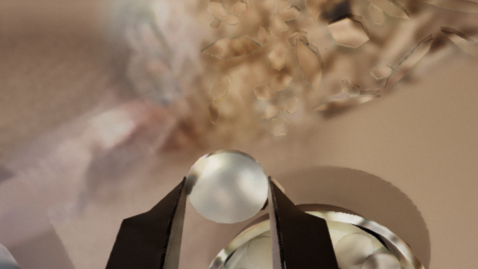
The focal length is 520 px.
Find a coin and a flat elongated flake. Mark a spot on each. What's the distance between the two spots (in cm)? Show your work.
Coin: at (228, 197), depth ≈ 15.7 cm
Flat elongated flake: at (311, 59), depth ≈ 29.2 cm
Difference across the image ≈ 7.5 cm
Depth difference = 29.2 - 15.7 = 13.5 cm
Total distance = √(difference across the image² + depth difference²) = √(7.5² + 13.5²) = 15.4 cm
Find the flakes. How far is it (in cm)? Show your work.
Position in the image: (400, 72)
Edge pixels: (384, 87), (433, 38)
Apparent span = √((433 - 384)² + (87 - 38)²) = 69 px
Actual span ≈ 3.7 cm
Depth = focal length × actual span / apparent span = 520 × 3.7 / 69 = 27.9 cm
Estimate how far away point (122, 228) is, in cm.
11.9
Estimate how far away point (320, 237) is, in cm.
11.6
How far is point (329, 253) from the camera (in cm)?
11.1
